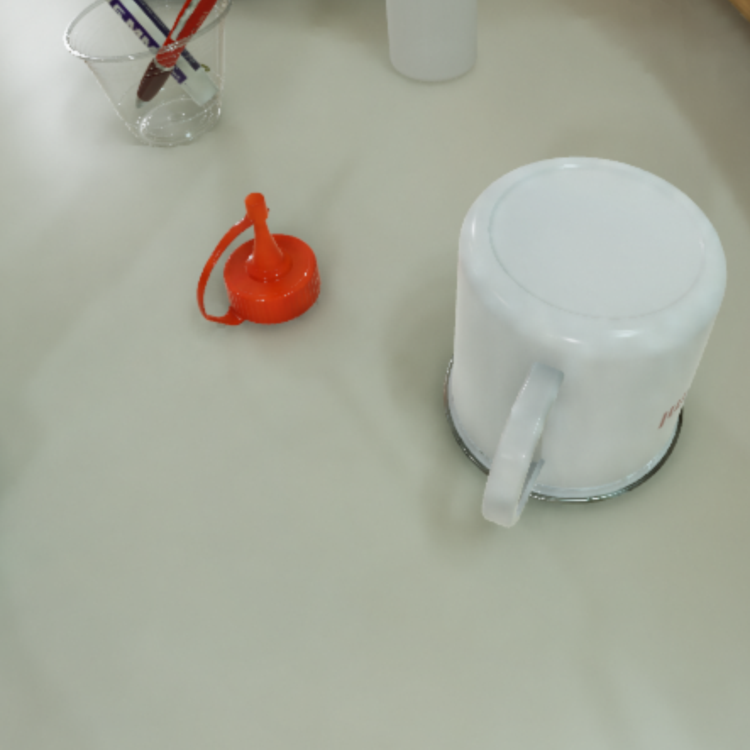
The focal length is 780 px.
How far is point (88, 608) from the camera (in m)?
0.264
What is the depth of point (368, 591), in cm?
26.0
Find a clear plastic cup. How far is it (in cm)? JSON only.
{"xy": [151, 105], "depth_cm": 39.8}
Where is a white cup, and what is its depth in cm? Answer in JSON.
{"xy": [595, 283], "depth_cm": 22.1}
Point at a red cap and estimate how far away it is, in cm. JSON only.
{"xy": [256, 285], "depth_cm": 33.3}
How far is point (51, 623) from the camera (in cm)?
26.1
